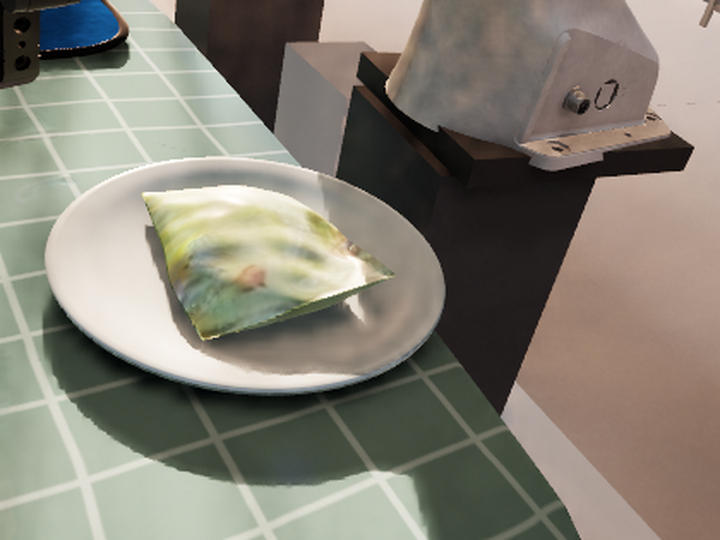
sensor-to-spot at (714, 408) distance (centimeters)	142.6
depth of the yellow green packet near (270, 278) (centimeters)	34.6
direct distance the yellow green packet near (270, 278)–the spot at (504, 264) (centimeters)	28.9
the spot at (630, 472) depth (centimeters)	125.8
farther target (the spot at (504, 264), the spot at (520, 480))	spot at (504, 264)
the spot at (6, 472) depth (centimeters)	27.2
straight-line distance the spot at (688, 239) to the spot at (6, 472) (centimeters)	193.0
